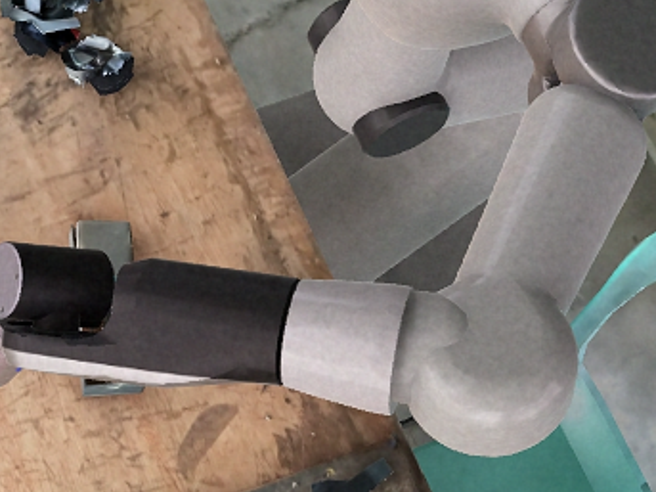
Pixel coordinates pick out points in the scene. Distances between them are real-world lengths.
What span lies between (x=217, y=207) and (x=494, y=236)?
0.551 metres

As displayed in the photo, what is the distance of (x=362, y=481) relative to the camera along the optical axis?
1552mm

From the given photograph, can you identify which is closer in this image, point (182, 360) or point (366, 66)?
point (182, 360)

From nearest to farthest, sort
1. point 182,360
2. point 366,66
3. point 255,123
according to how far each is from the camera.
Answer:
1. point 182,360
2. point 366,66
3. point 255,123

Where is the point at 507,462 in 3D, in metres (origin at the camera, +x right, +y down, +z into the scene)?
(0.238, 0.286, 2.080)

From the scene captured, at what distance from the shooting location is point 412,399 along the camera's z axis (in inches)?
43.96

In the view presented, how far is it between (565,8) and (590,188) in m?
0.163

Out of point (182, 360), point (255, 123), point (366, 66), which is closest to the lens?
point (182, 360)

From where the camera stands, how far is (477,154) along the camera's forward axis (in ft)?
6.296

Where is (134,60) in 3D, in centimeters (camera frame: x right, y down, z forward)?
(-20.6, -19.8, 170.1)

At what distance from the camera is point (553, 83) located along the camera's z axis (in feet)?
4.246

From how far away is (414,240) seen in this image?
2026mm

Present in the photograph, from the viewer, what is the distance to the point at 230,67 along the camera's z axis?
1.725 m

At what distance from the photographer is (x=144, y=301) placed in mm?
1134

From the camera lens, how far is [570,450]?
210.9 centimetres

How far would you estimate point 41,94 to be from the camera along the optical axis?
165.8 cm

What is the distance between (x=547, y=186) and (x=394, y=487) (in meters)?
0.491

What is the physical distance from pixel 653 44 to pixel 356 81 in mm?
449

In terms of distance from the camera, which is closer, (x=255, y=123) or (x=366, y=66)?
(x=366, y=66)

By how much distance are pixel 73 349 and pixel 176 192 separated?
522mm

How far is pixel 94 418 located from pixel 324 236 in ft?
1.885

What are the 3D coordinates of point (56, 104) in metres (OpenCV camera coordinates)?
(-0.283, -0.147, 1.658)
